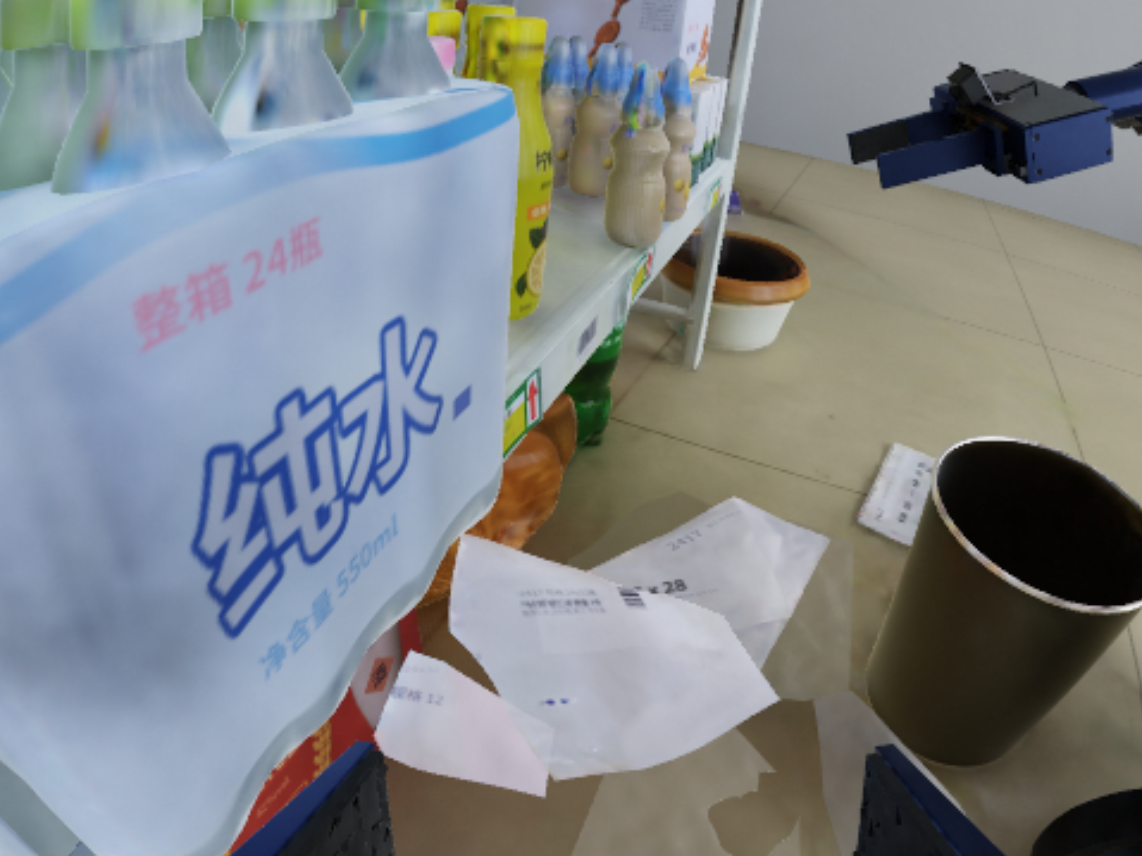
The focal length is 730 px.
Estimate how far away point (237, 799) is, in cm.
16.0
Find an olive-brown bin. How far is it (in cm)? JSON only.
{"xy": [1014, 532], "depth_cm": 69.6}
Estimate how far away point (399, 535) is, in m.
0.237
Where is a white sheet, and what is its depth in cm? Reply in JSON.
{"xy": [754, 571], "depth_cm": 79.8}
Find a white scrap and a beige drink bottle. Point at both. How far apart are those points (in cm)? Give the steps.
White scrap: at (432, 726), depth ≈ 54.6 cm
Beige drink bottle: at (644, 106), depth ≈ 62.2 cm
Difference in the image plane ≈ 56.4 cm
Depth difference = 62.2 - 54.6 = 7.6 cm
Straight-line distance = sqrt(difference in the image plane^2 + depth difference^2) = sqrt(56.4^2 + 7.6^2) = 56.9 cm
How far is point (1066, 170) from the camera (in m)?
0.468
